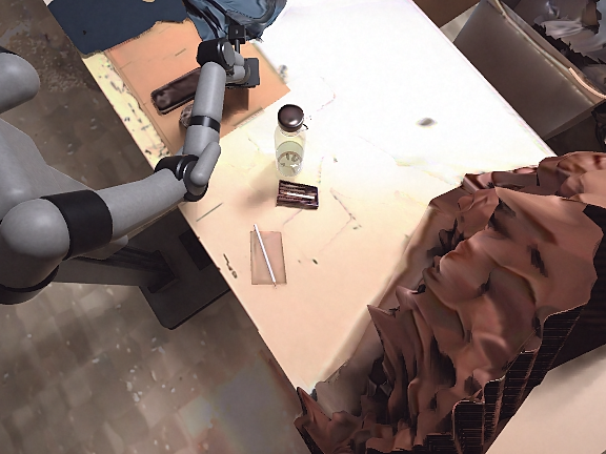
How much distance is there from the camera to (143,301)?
171.3 cm

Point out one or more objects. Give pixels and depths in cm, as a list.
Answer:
- tan cardboard sheet [145,57]: 97.8 cm
- dark round bottle cap [296,115]: 67.8 cm
- clear bottle [286,165]: 84.1 cm
- thin pinkish rectangular sheet [275,258]: 88.3 cm
- dark rounded rectangular block [182,85]: 94.9 cm

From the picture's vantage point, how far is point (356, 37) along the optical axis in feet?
3.35

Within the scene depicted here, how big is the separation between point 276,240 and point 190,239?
0.83 meters

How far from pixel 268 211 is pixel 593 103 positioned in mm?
1350

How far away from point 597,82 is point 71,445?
9.398 ft

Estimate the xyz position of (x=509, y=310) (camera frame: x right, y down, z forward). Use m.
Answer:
(0.290, 0.118, 0.510)

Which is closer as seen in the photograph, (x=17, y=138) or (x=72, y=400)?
(x=17, y=138)

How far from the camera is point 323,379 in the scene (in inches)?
32.88

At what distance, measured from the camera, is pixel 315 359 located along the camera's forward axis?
843 millimetres

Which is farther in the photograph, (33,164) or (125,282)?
(125,282)

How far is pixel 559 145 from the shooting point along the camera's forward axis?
1983 millimetres

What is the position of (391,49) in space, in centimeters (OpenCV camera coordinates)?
(25.5, -51.5, 101.8)

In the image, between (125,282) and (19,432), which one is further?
(19,432)

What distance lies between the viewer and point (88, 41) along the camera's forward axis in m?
0.96

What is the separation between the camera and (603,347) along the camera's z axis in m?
0.88

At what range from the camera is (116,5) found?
3.239 ft

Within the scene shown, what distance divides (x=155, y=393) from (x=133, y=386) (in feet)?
0.39
